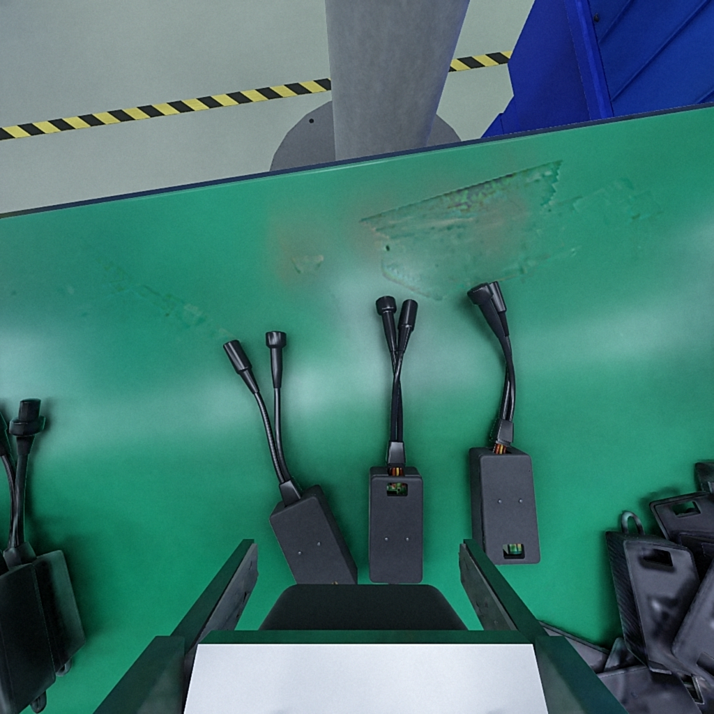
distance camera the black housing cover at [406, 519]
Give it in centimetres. 15.8
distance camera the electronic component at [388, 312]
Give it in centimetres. 16.8
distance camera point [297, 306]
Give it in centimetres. 18.2
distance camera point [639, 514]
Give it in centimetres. 17.7
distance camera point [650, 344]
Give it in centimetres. 18.3
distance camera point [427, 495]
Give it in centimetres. 17.6
